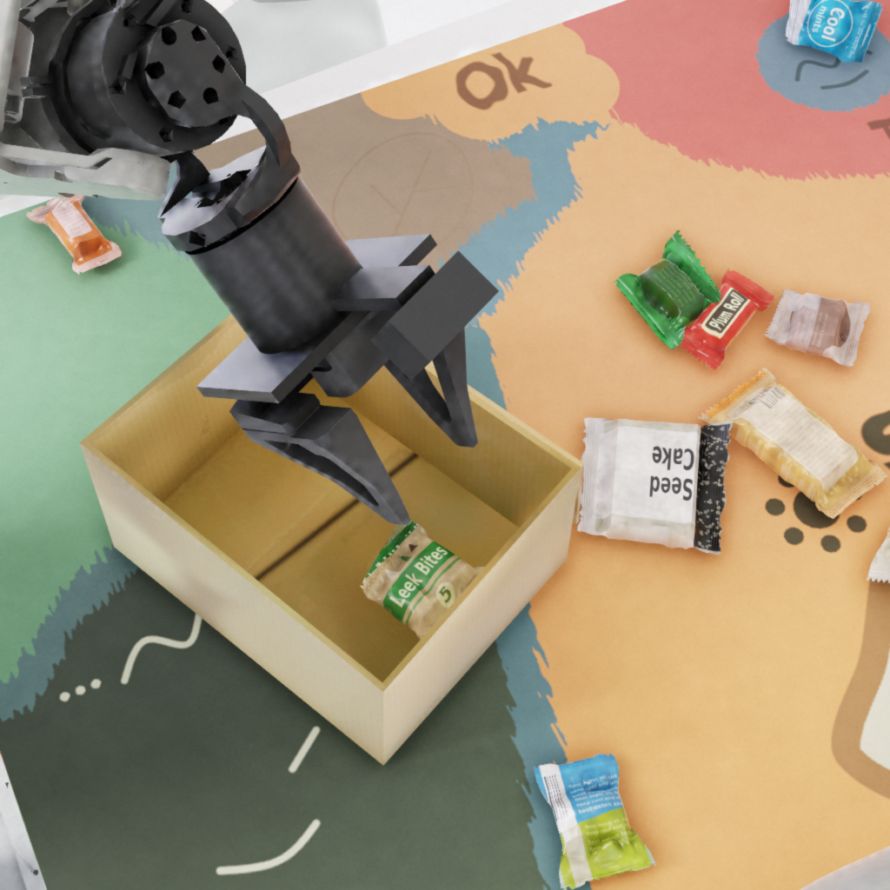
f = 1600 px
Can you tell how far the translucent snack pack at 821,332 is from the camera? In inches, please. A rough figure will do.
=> 35 inches
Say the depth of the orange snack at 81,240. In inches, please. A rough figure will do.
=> 37 inches
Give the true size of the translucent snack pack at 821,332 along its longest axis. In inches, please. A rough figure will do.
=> 2 inches
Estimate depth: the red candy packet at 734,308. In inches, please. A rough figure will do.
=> 36 inches
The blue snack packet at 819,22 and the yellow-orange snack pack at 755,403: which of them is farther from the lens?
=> the blue snack packet
